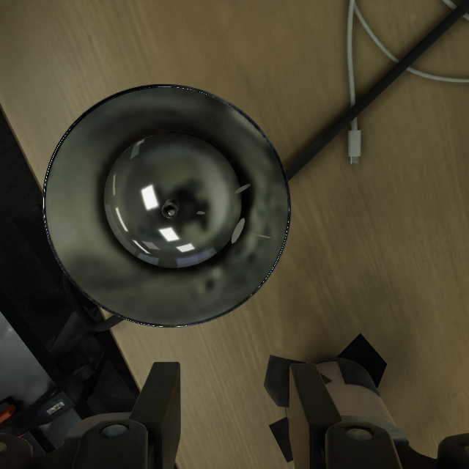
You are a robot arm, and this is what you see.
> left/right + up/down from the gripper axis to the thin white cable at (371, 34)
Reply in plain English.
The alignment correction needed for the thin white cable at (371, 34) in the gripper's own frame is 110 mm right and 186 mm up.
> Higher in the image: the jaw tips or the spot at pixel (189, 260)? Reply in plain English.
The spot at pixel (189, 260) is higher in the image.
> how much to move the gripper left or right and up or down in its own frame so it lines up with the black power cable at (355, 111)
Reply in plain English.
In the tool frame, pointing the fingers straight at the black power cable at (355, 111) calls for a shift of 99 mm right and 125 mm up.
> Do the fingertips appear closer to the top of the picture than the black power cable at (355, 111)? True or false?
False.
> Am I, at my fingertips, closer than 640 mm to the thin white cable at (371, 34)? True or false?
True.
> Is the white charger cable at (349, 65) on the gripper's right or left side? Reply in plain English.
Horizontally, the white charger cable at (349, 65) is offset from the gripper to the right.
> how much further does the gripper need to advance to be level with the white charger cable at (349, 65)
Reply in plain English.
The gripper's remaining advance to be level with the white charger cable at (349, 65) is 273 mm.
